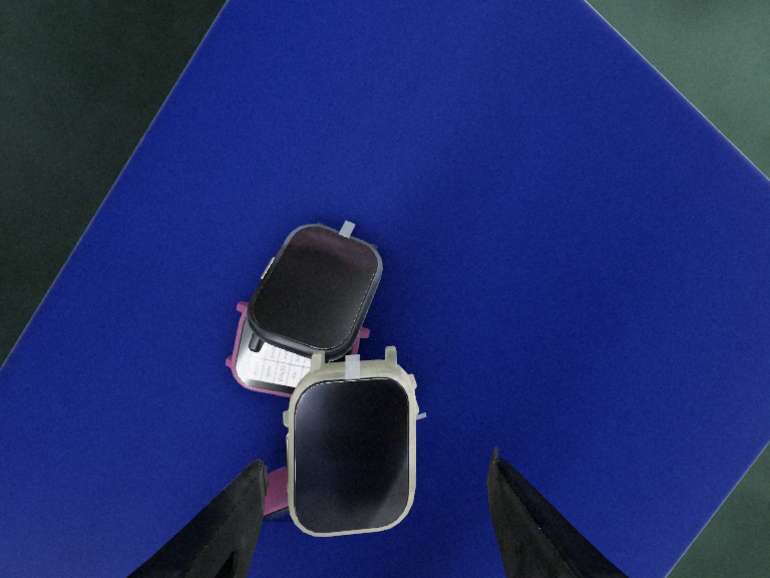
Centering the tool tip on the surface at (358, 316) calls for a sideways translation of 8 mm to the left.
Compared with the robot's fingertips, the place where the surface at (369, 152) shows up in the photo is higher.
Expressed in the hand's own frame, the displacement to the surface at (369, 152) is 5 mm to the left, 97 mm up and 77 mm forward.
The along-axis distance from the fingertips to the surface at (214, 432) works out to 41 mm.
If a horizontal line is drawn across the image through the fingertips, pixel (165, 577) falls below it.
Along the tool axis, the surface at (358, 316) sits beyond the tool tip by 33 mm.
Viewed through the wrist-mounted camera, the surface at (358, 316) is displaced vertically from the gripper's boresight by 38 mm up.
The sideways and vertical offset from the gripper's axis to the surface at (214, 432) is 79 mm to the left and 26 mm down.
